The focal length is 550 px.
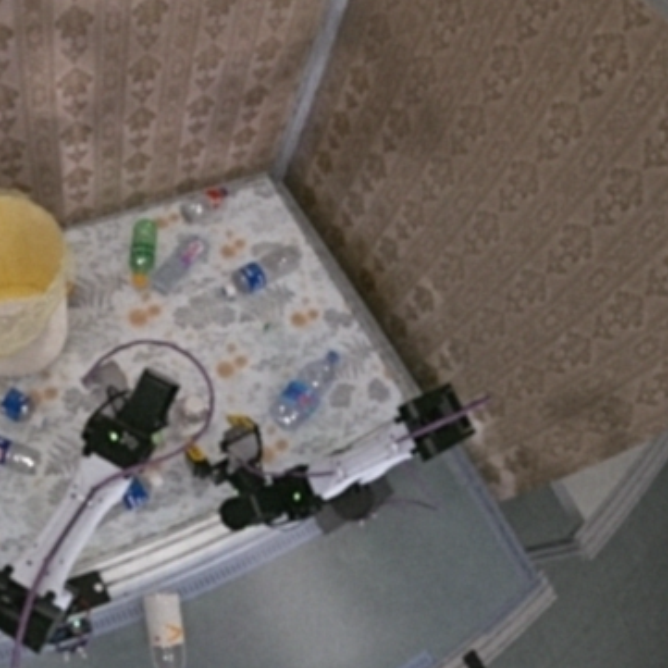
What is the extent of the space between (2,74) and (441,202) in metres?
0.85

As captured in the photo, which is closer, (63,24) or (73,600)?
(63,24)

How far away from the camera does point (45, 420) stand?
93.9cm

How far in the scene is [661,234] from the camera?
71.6 centimetres

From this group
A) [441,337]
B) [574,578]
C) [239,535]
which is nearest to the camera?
[239,535]

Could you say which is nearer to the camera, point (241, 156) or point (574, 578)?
point (241, 156)

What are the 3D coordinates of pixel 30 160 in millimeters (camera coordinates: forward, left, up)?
(914, 595, 327)

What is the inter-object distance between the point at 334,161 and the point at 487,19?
1.868 feet

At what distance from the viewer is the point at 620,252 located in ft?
2.58

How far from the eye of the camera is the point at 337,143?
1228 millimetres

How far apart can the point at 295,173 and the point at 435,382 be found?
660 mm

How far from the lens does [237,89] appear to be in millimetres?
1090

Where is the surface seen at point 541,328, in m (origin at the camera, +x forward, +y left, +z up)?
(0.977, -0.385, -0.006)

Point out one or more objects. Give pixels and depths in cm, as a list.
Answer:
- cream bin (23, 261): 97.4 cm
- clear plastic bottle (308, 393): 114.3 cm

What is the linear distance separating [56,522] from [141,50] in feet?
2.62

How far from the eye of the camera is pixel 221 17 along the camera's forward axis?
34.62 inches

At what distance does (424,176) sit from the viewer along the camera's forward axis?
105.8cm

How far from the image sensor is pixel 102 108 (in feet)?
2.99
